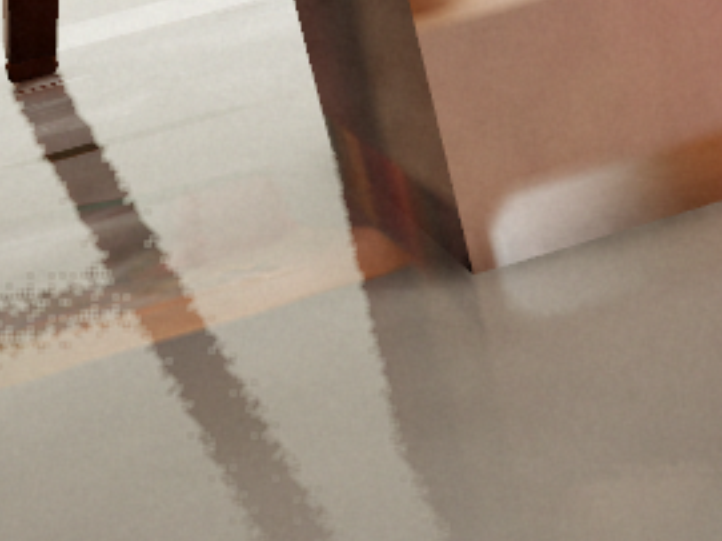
1. What's the distance from my viewpoint to pixel column 472, row 81 (millimetres)? Format: JSON
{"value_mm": 166}
2. So how far is pixel column 443, row 83 from pixel column 648, row 89 (millimetres)? Format: JSON
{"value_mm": 27}
3. 130 millimeters — is pixel column 648, row 89 closer than that to the camera? Format: JSON
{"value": false}
